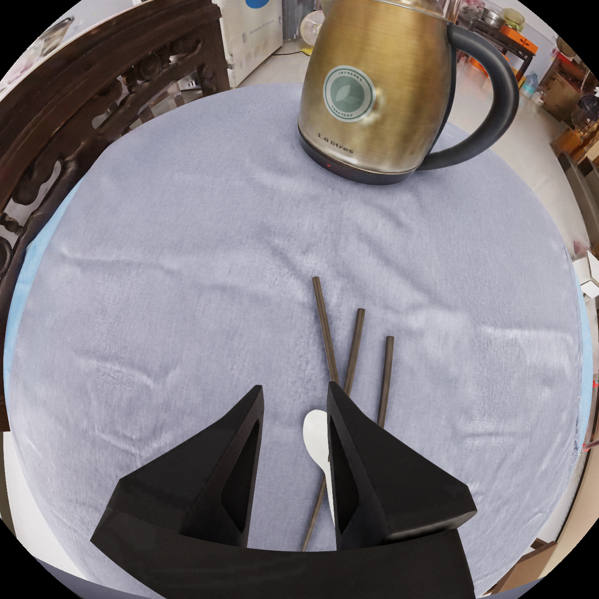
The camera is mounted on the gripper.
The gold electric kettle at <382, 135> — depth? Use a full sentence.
The camera is separated from the gold electric kettle at <382, 135> by 0.187 m.
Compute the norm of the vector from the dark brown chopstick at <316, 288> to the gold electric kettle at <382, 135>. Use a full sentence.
The dark brown chopstick at <316, 288> and the gold electric kettle at <382, 135> are 0.152 m apart.
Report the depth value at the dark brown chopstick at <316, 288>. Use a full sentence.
The z-distance from the camera to the dark brown chopstick at <316, 288> is 0.215 m.
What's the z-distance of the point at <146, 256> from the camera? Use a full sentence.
From the viewpoint of this photo, the point at <146, 256> is 0.228 m away.
